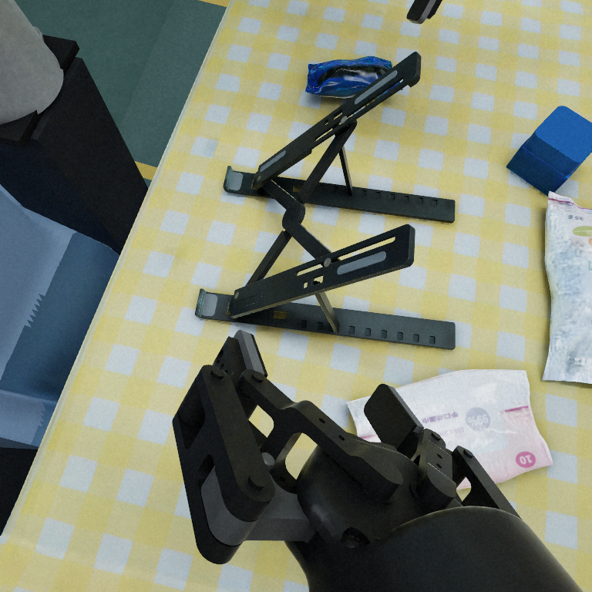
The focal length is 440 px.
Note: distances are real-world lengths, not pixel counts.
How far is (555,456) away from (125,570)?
40.2 cm

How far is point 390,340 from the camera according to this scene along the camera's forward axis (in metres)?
0.44

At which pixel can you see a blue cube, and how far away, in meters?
(556,146), 0.468 meters

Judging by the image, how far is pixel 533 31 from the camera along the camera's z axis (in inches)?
24.22

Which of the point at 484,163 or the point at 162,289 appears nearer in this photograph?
the point at 162,289

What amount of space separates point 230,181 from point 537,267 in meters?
0.36

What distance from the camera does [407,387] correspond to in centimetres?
41.0

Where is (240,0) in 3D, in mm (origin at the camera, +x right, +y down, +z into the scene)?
(-79, -426, 628)

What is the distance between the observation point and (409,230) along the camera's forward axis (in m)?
0.28

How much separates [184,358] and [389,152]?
0.34 m

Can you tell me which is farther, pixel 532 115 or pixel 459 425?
pixel 532 115

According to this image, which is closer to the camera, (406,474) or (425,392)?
(406,474)

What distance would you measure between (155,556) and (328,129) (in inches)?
16.12

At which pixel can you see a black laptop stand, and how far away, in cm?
[257, 304], 39.8 cm

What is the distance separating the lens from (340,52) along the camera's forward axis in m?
0.59

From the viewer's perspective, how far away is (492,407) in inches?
15.83

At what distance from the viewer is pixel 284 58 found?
23.17 inches

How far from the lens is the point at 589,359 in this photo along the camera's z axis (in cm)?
43.0

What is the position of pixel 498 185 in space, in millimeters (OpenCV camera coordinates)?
(242, -132, 521)
